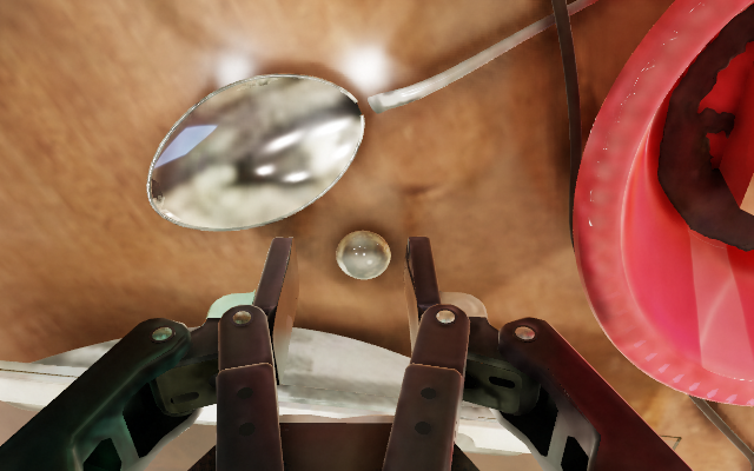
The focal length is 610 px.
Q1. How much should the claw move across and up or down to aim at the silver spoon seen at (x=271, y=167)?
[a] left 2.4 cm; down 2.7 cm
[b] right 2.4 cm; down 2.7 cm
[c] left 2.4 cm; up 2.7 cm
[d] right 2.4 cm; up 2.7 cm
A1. [c] left 2.4 cm; up 2.7 cm

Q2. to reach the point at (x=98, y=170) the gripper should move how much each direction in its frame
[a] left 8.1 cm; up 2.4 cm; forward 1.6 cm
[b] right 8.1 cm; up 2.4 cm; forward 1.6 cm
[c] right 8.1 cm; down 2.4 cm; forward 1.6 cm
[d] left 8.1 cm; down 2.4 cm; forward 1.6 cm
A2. [a] left 8.1 cm; up 2.4 cm; forward 1.6 cm

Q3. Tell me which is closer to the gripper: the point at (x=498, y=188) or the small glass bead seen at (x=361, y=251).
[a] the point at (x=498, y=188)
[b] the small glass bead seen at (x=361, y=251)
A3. [b] the small glass bead seen at (x=361, y=251)

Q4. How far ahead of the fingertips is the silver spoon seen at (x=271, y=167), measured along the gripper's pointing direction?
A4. 1.1 cm

